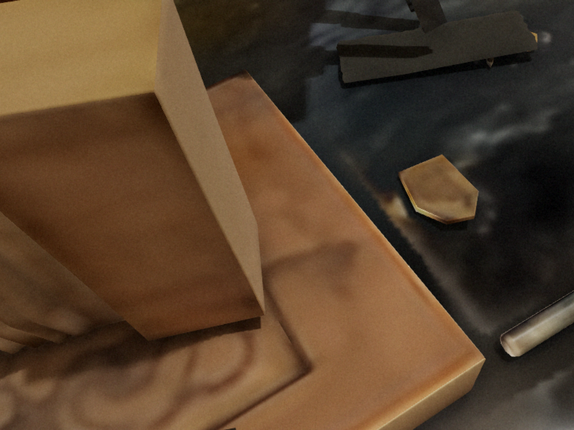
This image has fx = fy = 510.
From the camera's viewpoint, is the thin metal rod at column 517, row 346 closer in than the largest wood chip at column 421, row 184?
yes

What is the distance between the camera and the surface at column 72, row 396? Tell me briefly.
Around 6.6 in.

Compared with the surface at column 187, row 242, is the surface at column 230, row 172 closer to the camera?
no

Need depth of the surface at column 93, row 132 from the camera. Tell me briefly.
Maybe 3.7 in.

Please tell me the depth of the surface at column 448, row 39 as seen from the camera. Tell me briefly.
Roughly 10.9 in from the viewpoint.

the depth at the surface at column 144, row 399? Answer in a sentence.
The camera is 6.4 in from the surface at column 144, row 399.

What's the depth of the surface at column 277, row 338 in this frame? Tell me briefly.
Somewhere near 6.7 in.

